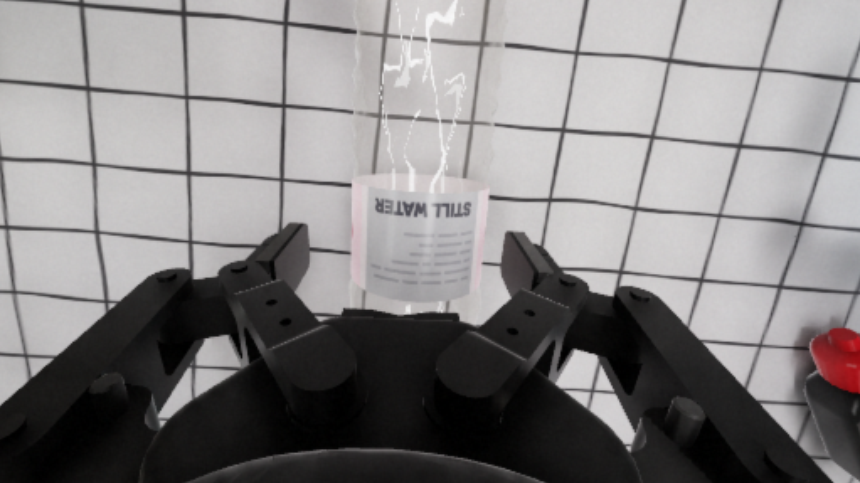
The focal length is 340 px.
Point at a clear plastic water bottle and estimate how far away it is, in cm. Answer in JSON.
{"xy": [424, 199], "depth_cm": 12.2}
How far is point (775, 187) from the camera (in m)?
0.187
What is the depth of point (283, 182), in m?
0.180
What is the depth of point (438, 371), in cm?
6.1
